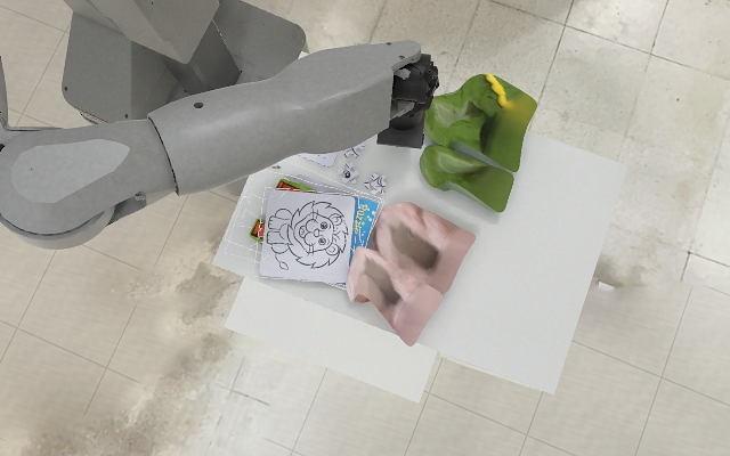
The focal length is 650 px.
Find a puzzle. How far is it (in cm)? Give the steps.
Location: (293, 228)
Endpoints: (257, 231), (355, 240)
Size in pixels = sqrt((355 - 257)^2 + (240 - 231)^2) = 98 px
Real size: about 15.2 cm
Distance = focal length * real size / size in pixels = 650 * 15.2 / 98 = 100.8 cm
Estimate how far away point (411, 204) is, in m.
0.966
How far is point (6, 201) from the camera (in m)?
0.615
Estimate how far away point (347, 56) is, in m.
0.767
